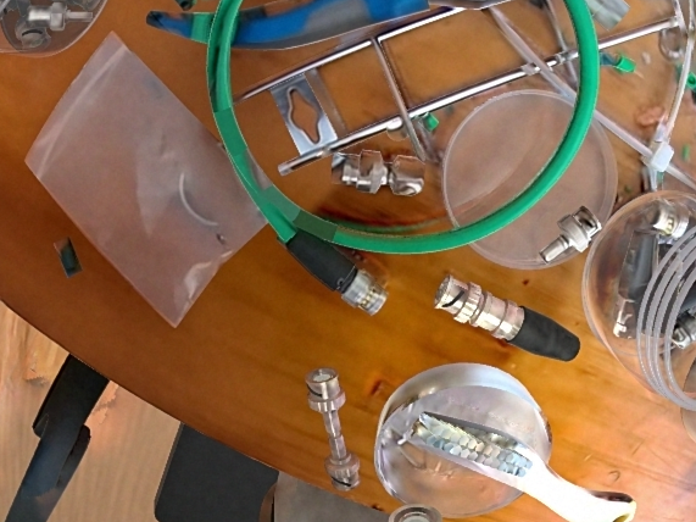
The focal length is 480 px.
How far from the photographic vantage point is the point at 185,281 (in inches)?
7.21

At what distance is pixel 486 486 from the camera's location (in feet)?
0.64

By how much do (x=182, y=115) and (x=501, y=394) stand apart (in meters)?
0.16

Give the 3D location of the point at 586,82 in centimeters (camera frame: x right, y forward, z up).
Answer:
(6.8, 12.0, 5.2)

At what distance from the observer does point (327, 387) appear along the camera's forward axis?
0.584 feet

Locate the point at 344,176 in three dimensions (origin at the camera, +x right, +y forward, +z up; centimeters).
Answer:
(-0.1, 15.9, 2.8)

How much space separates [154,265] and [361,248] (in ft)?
0.28

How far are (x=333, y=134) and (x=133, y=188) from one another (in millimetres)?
82

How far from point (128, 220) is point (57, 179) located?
0.04m

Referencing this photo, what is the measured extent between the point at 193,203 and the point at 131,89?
5.1 centimetres

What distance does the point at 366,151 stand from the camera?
15.9 cm

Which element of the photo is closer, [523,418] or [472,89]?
[472,89]

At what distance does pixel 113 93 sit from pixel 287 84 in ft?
0.23

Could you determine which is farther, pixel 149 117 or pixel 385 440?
pixel 385 440

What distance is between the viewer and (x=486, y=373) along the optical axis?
172 millimetres

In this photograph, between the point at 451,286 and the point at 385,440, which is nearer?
the point at 451,286

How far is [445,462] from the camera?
19.4 centimetres

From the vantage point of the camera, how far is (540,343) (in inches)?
6.44

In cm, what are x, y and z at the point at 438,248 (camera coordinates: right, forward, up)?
(3.0, 15.9, 0.4)

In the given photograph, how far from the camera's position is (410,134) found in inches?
6.24

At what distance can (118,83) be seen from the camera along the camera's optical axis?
0.543ft
